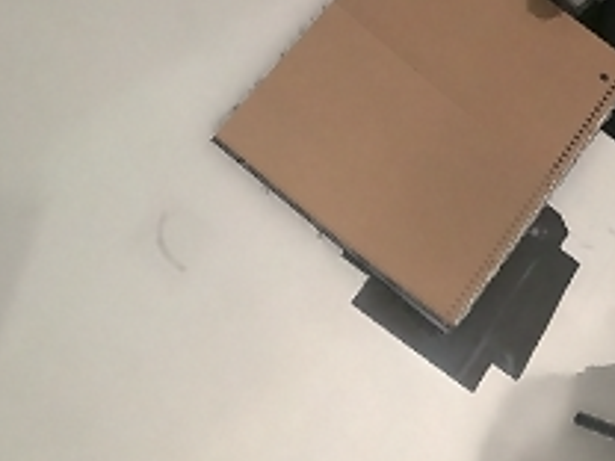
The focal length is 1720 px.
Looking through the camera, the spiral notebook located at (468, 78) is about 1198mm away.
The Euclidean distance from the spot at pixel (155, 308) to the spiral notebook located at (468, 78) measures 278mm.
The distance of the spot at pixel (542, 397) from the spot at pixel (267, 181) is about 235mm.
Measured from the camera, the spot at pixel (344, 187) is 1147mm away.
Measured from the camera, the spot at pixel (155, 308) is 1096mm away.
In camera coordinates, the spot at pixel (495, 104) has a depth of 1196mm.
